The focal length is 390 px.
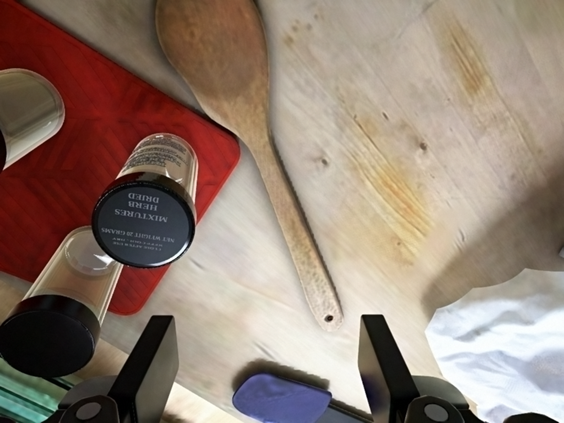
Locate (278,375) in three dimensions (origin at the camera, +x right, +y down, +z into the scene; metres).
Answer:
(-0.003, 0.172, 0.413)

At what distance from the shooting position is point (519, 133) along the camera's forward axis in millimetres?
338

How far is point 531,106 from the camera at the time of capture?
1.078ft

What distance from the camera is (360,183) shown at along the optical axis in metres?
0.333

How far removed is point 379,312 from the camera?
39.8 cm

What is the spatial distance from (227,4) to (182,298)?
241 millimetres

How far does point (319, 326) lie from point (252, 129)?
0.698ft

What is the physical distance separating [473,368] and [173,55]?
372mm

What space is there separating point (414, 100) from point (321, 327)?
230mm

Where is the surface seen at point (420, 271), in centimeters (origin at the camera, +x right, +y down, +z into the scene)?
(13.5, 5.8, 38.4)

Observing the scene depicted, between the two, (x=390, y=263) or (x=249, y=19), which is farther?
(x=390, y=263)

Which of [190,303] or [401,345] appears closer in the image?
[190,303]

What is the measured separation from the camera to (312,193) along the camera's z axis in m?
0.330

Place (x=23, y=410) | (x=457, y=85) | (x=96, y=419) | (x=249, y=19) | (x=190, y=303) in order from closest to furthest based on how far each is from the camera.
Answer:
1. (x=96, y=419)
2. (x=249, y=19)
3. (x=457, y=85)
4. (x=190, y=303)
5. (x=23, y=410)

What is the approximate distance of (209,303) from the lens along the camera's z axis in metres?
0.361

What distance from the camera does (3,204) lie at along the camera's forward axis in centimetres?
29.0

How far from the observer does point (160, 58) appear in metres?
0.269

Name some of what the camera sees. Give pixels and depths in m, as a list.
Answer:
- wooden spoon (234, 81): 0.276 m
